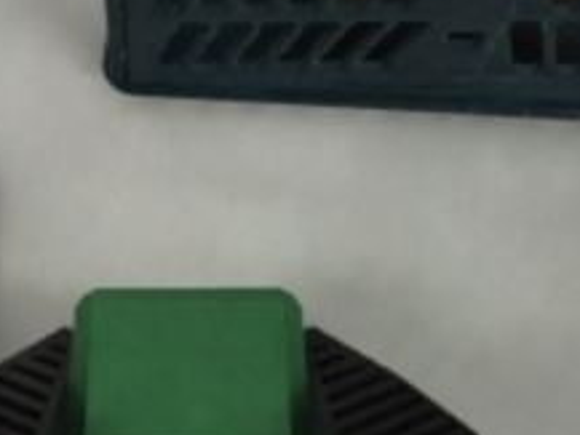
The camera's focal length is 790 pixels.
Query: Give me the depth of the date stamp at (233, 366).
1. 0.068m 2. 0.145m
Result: 2. 0.145m
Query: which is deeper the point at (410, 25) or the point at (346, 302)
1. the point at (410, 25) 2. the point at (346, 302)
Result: 1. the point at (410, 25)
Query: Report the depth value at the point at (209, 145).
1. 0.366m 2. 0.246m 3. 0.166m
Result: 2. 0.246m
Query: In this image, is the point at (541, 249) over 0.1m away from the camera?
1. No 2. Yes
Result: 2. Yes
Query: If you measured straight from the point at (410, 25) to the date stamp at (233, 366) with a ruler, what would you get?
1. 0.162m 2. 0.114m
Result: 1. 0.162m
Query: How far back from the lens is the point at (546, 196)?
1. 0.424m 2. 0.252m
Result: 2. 0.252m
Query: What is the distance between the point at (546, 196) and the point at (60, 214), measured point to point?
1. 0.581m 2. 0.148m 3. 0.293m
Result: 2. 0.148m
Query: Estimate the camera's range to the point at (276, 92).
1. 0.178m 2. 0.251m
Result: 2. 0.251m
